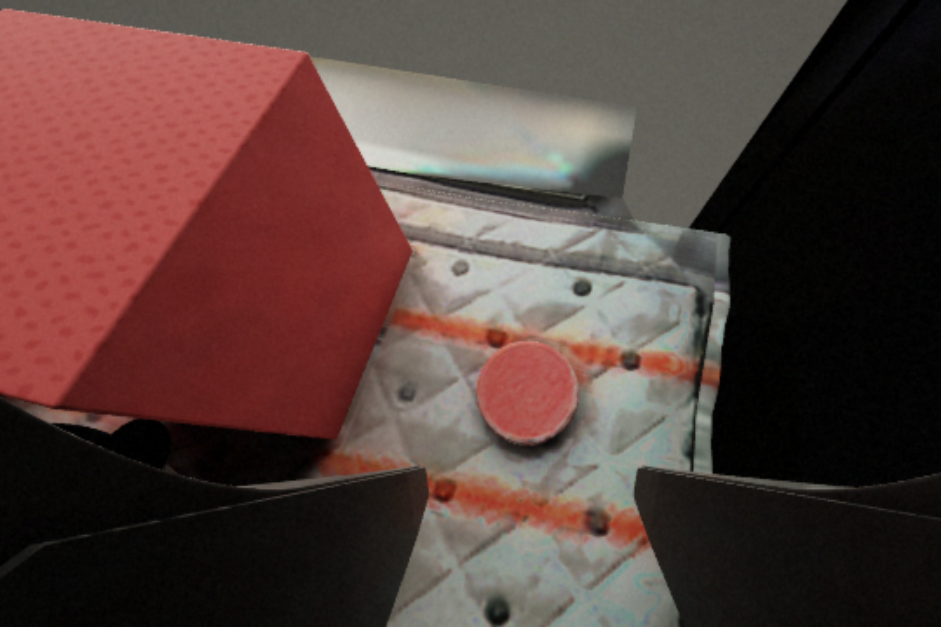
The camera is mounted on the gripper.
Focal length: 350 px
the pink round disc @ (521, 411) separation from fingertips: 4 centimeters
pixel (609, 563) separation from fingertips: 6 centimeters
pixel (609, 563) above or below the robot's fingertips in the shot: below
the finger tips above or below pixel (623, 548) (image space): above
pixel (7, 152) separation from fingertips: 15 centimeters
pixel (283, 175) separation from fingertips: 11 centimeters
